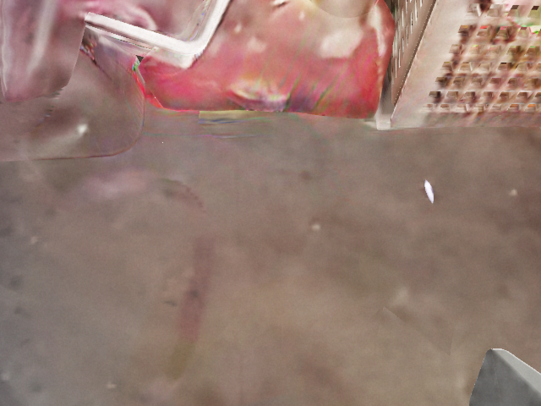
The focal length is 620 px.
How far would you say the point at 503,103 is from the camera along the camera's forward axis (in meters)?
0.731

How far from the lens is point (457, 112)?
75.6 cm

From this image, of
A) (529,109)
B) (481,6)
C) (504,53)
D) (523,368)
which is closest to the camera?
(523,368)

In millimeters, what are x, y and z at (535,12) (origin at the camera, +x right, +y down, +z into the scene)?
(242, -174, 573)

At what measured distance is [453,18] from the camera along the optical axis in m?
0.566

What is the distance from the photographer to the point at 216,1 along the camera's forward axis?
678 mm

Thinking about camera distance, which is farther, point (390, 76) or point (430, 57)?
point (390, 76)

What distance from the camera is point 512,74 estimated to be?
0.665m

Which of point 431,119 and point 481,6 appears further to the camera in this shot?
point 431,119

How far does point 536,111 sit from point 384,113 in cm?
23.7

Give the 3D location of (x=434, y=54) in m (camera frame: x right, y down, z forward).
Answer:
(0.164, -0.149, 0.628)

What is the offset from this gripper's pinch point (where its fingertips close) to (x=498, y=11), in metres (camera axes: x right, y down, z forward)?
(0.213, -0.202, 0.457)

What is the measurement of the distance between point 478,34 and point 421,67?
0.230ft

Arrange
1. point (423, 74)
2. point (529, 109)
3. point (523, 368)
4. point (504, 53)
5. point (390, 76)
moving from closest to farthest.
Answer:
1. point (523, 368)
2. point (504, 53)
3. point (423, 74)
4. point (529, 109)
5. point (390, 76)

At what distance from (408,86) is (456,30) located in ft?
0.379

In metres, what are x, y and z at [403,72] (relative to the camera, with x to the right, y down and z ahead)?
(0.154, -0.151, 0.724)

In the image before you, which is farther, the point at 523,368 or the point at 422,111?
the point at 422,111

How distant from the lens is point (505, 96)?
0.723m

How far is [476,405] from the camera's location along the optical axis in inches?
4.40

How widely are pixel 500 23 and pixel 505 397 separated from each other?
1.772ft

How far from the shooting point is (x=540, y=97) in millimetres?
721

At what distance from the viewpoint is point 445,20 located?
0.570 m

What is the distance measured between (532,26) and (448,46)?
3.02 inches

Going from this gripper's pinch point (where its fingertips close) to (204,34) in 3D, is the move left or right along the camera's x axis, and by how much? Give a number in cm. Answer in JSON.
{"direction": "left", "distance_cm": 6.3}

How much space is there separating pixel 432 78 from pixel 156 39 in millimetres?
298

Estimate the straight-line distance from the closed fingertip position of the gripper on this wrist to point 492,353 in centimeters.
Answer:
4.5
